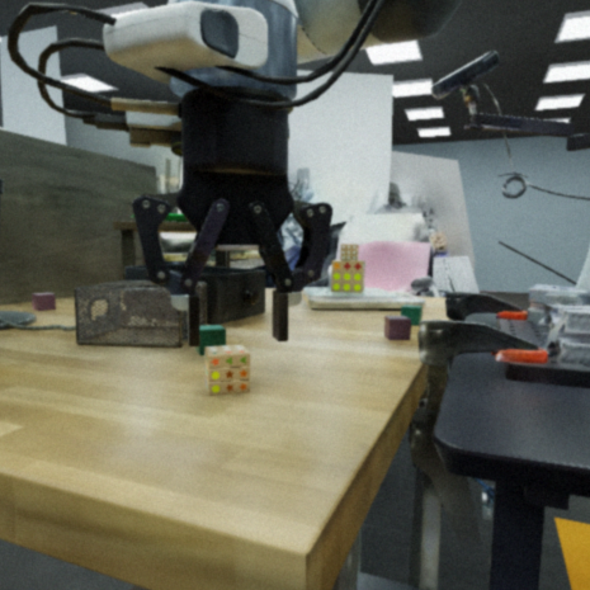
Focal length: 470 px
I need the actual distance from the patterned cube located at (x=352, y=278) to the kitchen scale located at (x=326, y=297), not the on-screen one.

0.074 meters

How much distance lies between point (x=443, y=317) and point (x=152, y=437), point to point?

0.551 meters

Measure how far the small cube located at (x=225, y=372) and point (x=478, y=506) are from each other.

1.456 meters

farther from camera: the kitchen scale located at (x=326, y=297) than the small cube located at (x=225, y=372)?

yes

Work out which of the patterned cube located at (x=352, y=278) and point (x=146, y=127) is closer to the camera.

point (x=146, y=127)

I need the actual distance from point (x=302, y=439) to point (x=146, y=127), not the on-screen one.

0.273 meters

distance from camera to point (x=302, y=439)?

0.261 meters

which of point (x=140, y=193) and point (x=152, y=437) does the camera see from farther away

point (x=140, y=193)

